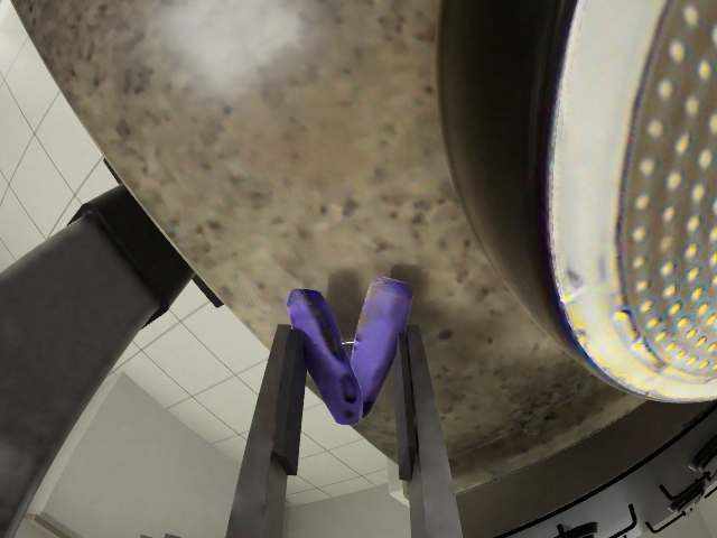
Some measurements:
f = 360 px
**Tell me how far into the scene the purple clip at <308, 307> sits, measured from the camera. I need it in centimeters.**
10.1 cm

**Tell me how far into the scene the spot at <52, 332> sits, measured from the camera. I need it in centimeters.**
19.1 cm

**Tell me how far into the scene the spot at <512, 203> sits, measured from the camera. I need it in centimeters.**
7.5 cm

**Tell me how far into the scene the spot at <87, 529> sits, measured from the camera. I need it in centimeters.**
86.0 cm

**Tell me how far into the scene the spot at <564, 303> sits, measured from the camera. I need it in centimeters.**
7.9 cm

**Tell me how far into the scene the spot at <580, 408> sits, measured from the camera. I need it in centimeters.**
16.3 cm

